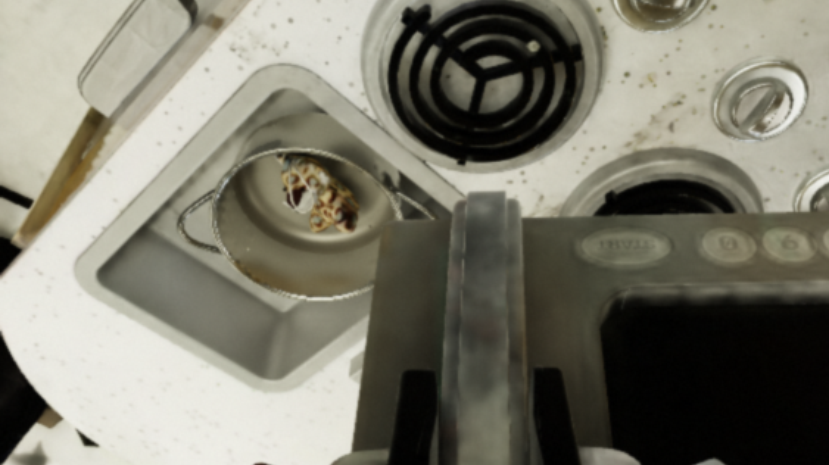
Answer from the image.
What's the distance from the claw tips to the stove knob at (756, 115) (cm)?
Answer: 37.1 cm
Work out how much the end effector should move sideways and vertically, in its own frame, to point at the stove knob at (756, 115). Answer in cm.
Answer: right: 15.7 cm; down: 2.8 cm
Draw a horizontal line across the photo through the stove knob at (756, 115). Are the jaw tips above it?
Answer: no
